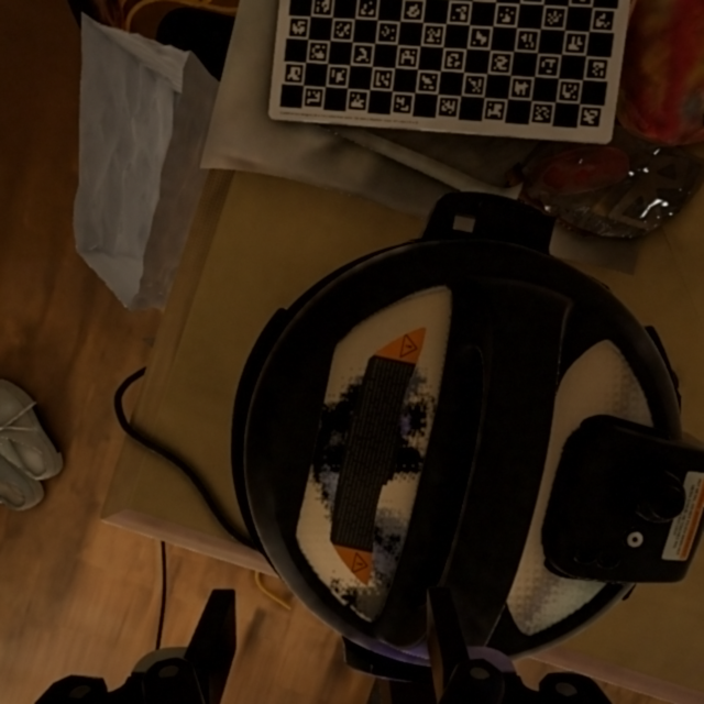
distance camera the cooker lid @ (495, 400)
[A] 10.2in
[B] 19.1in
[A] 10.2in
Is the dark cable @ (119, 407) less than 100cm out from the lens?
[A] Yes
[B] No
[A] Yes
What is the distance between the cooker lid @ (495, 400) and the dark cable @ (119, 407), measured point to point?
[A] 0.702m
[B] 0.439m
[B] 0.439m
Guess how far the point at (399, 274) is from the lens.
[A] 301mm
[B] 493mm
[A] 301mm
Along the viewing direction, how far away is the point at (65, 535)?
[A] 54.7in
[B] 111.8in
[A] 54.7in
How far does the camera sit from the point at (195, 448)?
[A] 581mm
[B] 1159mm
[A] 581mm
